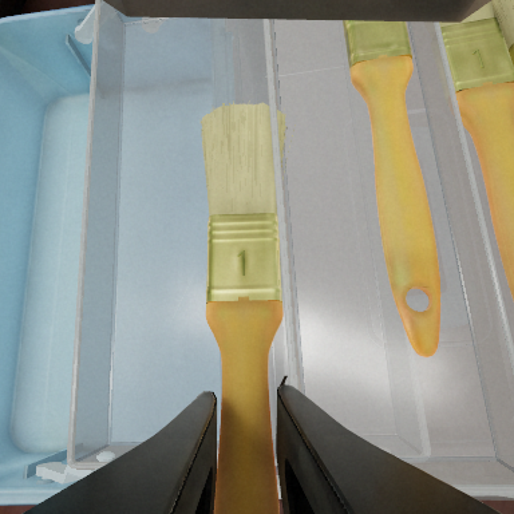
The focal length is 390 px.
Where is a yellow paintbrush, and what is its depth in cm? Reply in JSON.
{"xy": [237, 157], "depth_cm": 12.3}
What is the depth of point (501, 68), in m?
0.131
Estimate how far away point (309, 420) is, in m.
0.070
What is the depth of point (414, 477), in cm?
4.8
